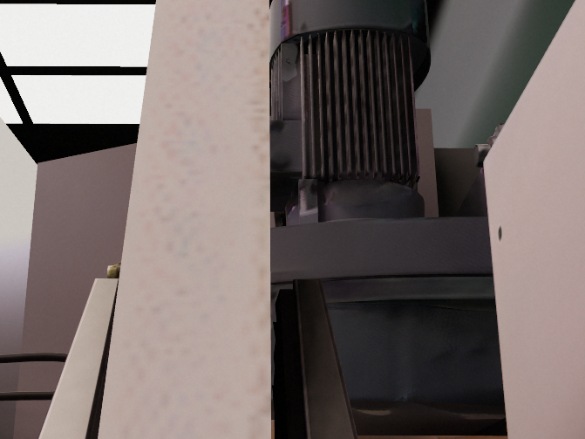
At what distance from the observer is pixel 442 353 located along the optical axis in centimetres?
118.8

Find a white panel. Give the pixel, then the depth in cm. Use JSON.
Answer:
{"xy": [177, 320], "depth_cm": 10.4}

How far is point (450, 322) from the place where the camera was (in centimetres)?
120.8

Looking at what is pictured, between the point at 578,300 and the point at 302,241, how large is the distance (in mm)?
768

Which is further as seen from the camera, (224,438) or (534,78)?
(534,78)

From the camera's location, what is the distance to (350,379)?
1.156m

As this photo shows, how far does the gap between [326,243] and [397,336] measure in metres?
0.150

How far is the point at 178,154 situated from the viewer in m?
0.123

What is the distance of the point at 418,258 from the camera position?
1.197 metres

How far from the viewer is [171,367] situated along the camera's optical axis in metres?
0.100

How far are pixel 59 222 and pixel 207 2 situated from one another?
1.570 meters

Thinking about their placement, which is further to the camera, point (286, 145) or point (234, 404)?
point (286, 145)

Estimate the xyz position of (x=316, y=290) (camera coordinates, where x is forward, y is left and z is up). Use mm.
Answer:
(131, -3, -10)

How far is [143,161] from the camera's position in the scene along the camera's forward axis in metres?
0.122

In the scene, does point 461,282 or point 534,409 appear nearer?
point 534,409

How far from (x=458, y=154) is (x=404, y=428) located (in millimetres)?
685

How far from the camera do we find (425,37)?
141.8cm

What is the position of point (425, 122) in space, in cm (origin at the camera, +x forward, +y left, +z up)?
(176.9, -24.7, 18.1)
